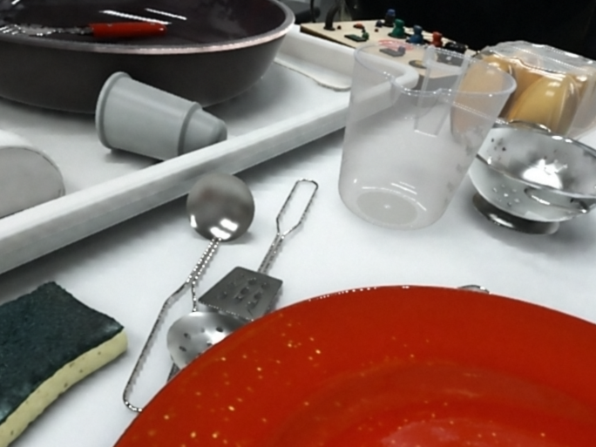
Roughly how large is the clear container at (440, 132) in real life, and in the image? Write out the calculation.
True size ≈ 10.8 cm
Opposite edges: (415, 229), (437, 48)
Size in the image = √((437 − 415)² + (229 − 48)²) = 182 px
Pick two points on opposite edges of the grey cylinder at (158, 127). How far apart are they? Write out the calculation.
True size ≈ 3.9 cm
Opposite edges: (147, 155), (172, 95)
Size in the image = √((172 − 147)² + (155 − 95)²) = 65 px
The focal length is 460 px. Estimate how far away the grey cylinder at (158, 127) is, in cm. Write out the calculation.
Depth = focal length × true size / size in the image = 460 × 3.9 / 65 = 27.6 cm
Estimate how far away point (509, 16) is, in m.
0.957
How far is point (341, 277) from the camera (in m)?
0.238
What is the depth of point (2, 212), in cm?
23.1
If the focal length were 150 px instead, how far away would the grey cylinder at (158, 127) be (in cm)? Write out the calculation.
Depth = focal length × true size / size in the image = 150 × 3.9 / 65 = 9.0 cm
